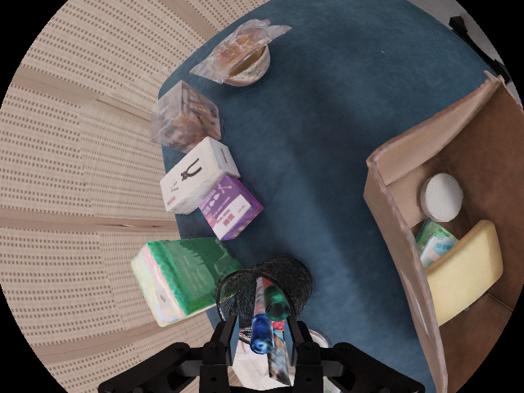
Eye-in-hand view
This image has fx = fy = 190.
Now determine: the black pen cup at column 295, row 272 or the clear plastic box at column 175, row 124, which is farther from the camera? The clear plastic box
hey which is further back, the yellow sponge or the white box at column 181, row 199 The white box
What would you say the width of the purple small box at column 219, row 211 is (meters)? 0.072 m
